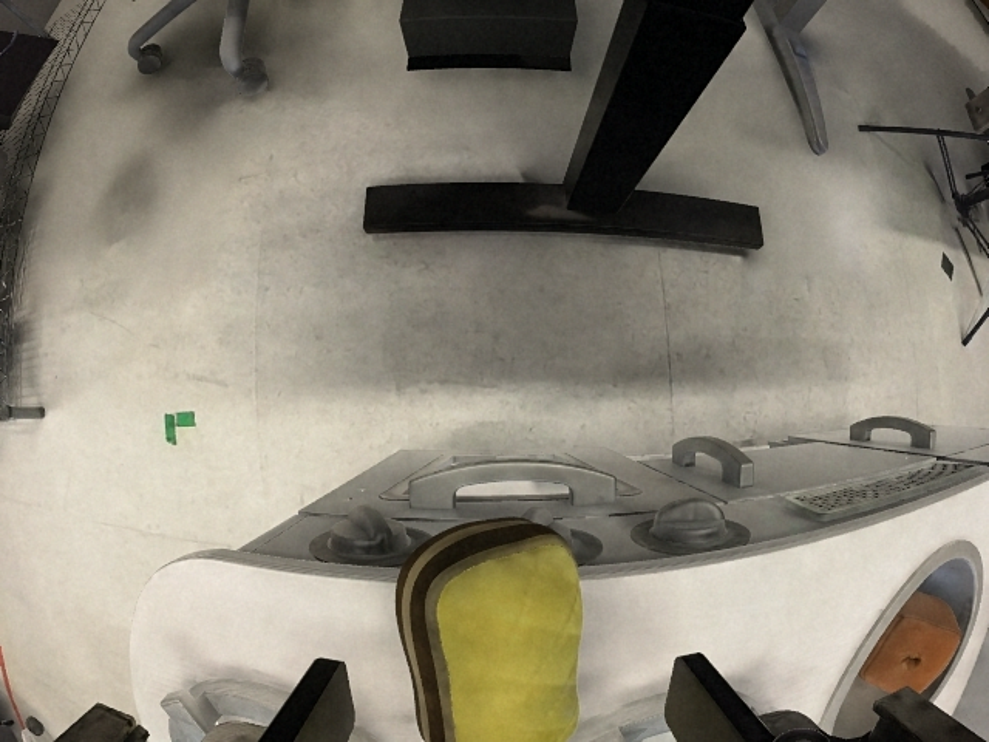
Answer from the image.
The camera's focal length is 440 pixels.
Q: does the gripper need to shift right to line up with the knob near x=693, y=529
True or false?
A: true
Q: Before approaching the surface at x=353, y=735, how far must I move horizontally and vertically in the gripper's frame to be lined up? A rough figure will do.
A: Aligning the claw with the surface at x=353, y=735 in gripper coordinates takes 6 cm to the left and 7 cm down.
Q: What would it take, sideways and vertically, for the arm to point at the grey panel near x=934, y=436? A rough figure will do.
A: Shift it 42 cm to the right and 2 cm up.
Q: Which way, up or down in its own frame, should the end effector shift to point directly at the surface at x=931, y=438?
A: To aim directly at the surface at x=931, y=438, the end effector must shift, in its own frame, up.
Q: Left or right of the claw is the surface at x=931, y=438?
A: Right, judging by the image.
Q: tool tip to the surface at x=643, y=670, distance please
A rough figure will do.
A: The gap is 8 cm.
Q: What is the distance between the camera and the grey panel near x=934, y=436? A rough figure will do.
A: The depth is 26 cm.
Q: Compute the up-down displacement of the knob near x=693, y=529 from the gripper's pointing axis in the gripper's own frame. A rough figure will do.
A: Looks like 1 cm up.
